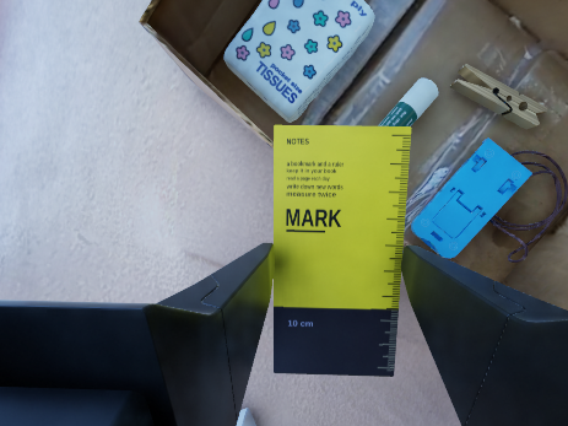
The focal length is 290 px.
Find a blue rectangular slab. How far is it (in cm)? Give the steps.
Location: (459, 213)
Endpoints: (426, 245), (510, 155)
Span in the image = √((510 − 426)² + (245 − 155)²) = 123 px
Real span ≈ 7.8 cm
Depth = focal length × real span / span in the image = 290 × 7.8 / 123 = 18.4 cm
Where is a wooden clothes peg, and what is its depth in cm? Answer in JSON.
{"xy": [490, 97], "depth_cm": 18.3}
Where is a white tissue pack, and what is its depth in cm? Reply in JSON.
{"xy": [263, 54], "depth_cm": 16.9}
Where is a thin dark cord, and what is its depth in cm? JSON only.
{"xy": [558, 201], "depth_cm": 19.6}
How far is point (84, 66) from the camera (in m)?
0.201
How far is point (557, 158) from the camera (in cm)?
19.9
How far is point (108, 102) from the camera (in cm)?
20.3
